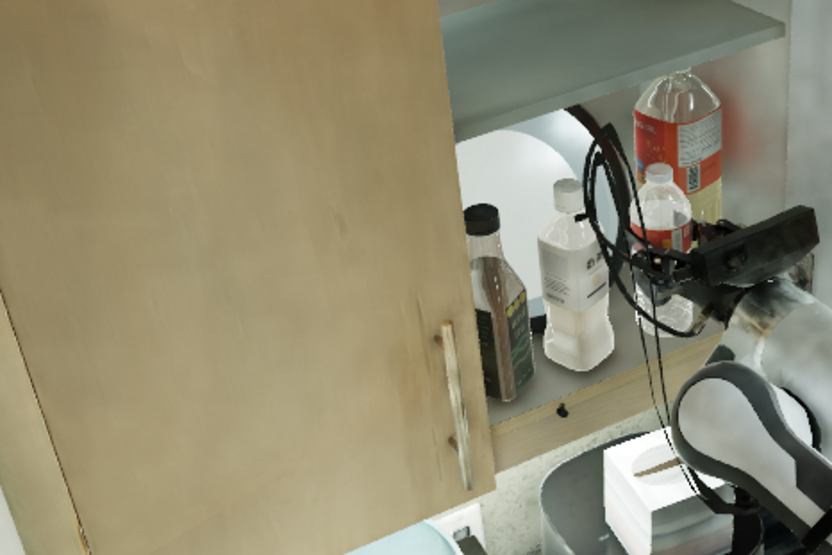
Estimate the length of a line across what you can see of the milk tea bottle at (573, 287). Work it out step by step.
Actual size ≈ 7.2 cm
Edge pixels: (541, 290), (608, 285)
Apparent size = √((608 − 541)² + (290 − 285)²) = 67 px
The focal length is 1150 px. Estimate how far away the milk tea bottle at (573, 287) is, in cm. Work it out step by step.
Distance from the camera = focal length × actual size ÷ apparent size = 1150 × 7.2 ÷ 67 = 123.6 cm
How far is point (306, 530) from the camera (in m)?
1.13
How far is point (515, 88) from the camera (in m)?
1.12
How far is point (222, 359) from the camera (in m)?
1.01
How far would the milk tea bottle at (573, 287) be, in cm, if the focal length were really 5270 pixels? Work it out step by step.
Distance from the camera = focal length × actual size ÷ apparent size = 5270 × 7.2 ÷ 67 = 566.3 cm
